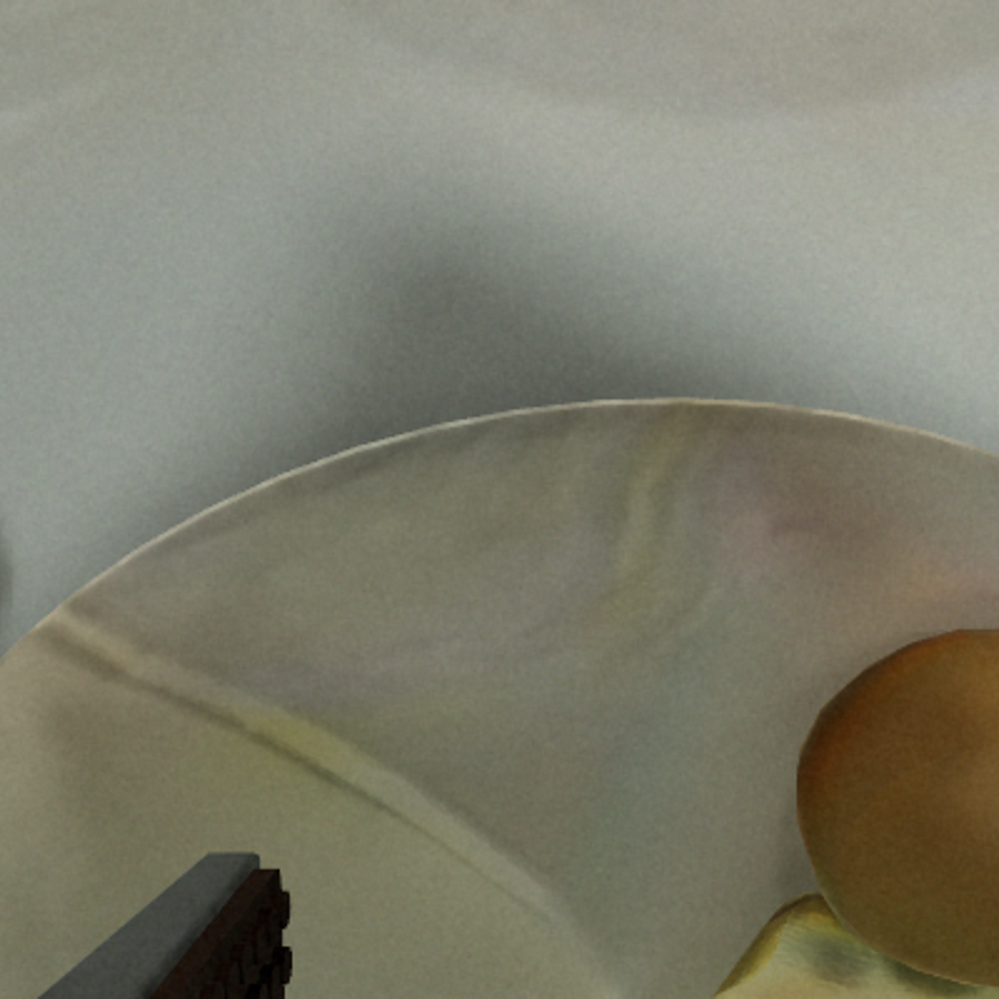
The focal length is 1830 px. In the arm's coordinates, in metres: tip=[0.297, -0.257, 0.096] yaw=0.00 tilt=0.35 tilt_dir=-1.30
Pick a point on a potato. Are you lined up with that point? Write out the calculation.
Potato: pixel (962, 795)
Going straight down, the gripper lands at: (664, 473)
Gap right in the picture ≈ 0.039 m
Gap up in the picture ≈ -0.040 m
Picture right, in the arm's axes = (cos(yaw), sin(yaw)) = (cos(0.00), sin(0.00)) = (1.000, 0.000)
Picture up, in the arm's axes = (-sin(yaw), cos(yaw)) = (0.000, 1.000)
Move = gap right × picture right + gap up × picture up = 0.039 × (1.000, 0.000) + (-0.040) × (0.000, 1.000) = (0.039, -0.040) m
Goal = tip + move = (0.297, -0.257) + (0.039, -0.040) = (0.336, -0.297) m
Length of the move = √(0.039² + (-0.040)²) = 0.056 m
Lined up (within 0.02 m)? 0.056 ≥ 0.02, so no
